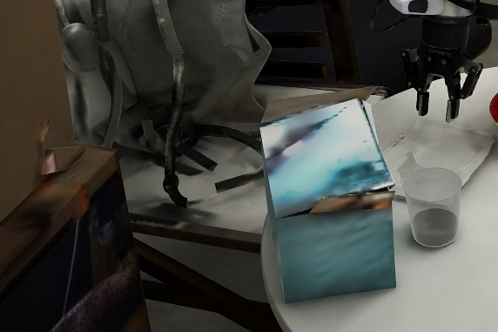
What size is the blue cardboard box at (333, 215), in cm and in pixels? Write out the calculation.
Physical span ≈ 30.9 cm
Edge pixels: (316, 94), (345, 294)
Span in pixels = sqrt((345 - 316)^2 + (294 - 94)^2) = 202 px
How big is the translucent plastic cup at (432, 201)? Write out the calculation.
Physical span ≈ 11.7 cm
Edge pixels: (432, 167), (432, 246)
Span in pixels = 246 - 167 = 79 px
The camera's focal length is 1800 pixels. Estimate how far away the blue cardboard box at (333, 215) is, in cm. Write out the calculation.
Depth = focal length * physical span / span in pixels = 1800 * 30.9 / 202 = 275.3 cm
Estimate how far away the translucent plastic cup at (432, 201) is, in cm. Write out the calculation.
Depth = focal length * physical span / span in pixels = 1800 * 11.7 / 79 = 266.6 cm
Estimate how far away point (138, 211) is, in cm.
306.5
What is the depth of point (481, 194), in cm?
276.6
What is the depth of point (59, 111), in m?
2.811
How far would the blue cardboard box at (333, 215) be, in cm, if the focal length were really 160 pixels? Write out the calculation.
Depth = focal length * physical span / span in pixels = 160 * 30.9 / 202 = 24.5 cm
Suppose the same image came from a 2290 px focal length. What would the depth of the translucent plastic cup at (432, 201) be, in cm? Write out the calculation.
Depth = focal length * physical span / span in pixels = 2290 * 11.7 / 79 = 339.2 cm
